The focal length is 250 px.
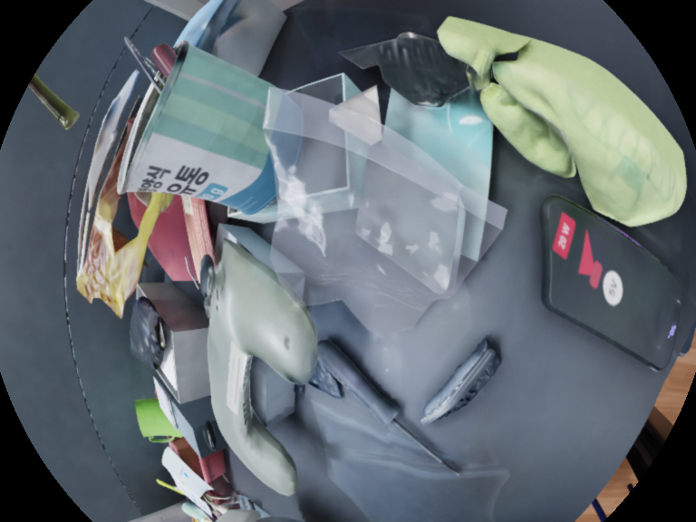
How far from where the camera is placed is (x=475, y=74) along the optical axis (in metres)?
0.101

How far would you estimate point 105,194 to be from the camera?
0.137 meters

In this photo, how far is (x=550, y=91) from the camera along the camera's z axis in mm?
80

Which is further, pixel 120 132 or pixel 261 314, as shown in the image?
pixel 120 132

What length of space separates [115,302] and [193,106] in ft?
0.528

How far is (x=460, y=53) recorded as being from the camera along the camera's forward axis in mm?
103

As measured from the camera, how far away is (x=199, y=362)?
0.783 feet

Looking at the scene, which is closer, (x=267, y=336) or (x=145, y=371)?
(x=267, y=336)

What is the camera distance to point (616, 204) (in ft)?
0.244

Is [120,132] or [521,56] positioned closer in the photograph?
[521,56]

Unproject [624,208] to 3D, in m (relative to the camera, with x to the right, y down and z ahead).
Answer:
(0.144, -0.027, 0.071)

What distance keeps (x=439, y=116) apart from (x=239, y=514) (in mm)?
371

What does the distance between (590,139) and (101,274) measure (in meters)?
0.340

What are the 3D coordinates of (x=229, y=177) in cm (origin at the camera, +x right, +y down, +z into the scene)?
(-6.7, -4.8, 12.7)

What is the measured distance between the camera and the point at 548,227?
0.333 feet

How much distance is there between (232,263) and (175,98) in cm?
11.8

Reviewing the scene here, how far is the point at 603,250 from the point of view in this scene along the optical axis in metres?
0.084
